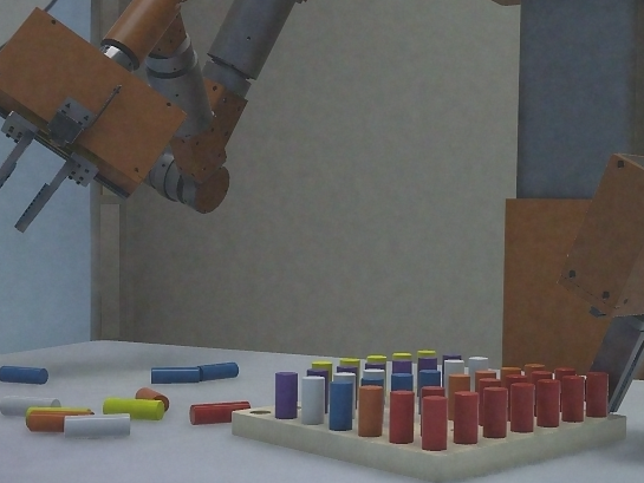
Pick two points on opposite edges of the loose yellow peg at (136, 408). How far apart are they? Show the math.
Physical span ≈ 4.3 cm
Endpoints: (102, 407), (164, 410)
Apparent span = sqrt((164 - 102)^2 + (410 - 407)^2) = 62 px
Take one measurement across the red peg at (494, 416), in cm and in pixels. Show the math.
Physical span ≈ 3.1 cm
Endpoints: (494, 439), (495, 387)
Apparent span = sqrt((495 - 494)^2 + (439 - 387)^2) = 52 px
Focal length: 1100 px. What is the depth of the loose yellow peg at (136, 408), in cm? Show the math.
Depth = focal length * physical span / apparent span = 1100 * 4.3 / 62 = 76.3 cm
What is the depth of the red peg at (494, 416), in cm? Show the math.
Depth = focal length * physical span / apparent span = 1100 * 3.1 / 52 = 65.6 cm
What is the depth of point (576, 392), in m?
0.707
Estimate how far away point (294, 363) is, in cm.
110.5
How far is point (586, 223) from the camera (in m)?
0.661
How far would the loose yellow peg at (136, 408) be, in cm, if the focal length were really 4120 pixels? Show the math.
Depth = focal length * physical span / apparent span = 4120 * 4.3 / 62 = 285.7 cm
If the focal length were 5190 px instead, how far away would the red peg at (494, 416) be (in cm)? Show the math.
Depth = focal length * physical span / apparent span = 5190 * 3.1 / 52 = 309.4 cm
